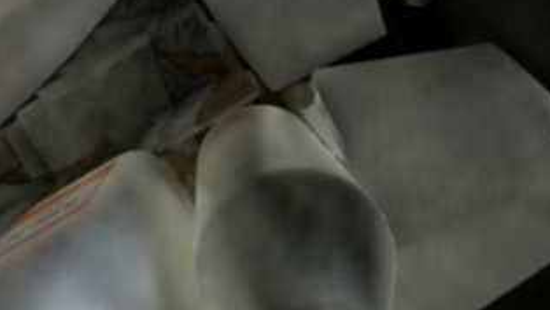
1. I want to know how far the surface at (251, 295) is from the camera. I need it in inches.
I'd estimate 7.4 in.
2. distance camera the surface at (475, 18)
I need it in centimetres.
It's about 40.8 cm away.
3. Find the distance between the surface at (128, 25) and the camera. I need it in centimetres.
It's about 40.4 cm away.
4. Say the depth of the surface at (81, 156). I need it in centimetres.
The depth is 39.9 cm.
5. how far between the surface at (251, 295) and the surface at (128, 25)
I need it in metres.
About 0.253 m.
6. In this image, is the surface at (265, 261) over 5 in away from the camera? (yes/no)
Yes.
